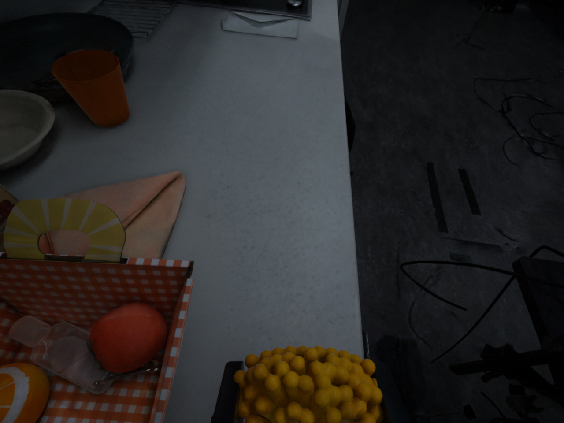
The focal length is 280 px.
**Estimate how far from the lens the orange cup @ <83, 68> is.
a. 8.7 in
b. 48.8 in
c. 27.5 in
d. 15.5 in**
d. 15.5 in

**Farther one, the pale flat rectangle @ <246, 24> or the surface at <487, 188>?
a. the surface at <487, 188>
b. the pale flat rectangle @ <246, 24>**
a. the surface at <487, 188>

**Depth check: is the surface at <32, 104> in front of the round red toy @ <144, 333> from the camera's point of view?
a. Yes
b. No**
b. No

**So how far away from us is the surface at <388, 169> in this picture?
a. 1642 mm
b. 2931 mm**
a. 1642 mm

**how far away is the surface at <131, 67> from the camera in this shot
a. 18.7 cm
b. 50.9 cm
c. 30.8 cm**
b. 50.9 cm

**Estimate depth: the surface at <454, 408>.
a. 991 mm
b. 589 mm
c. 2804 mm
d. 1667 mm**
a. 991 mm

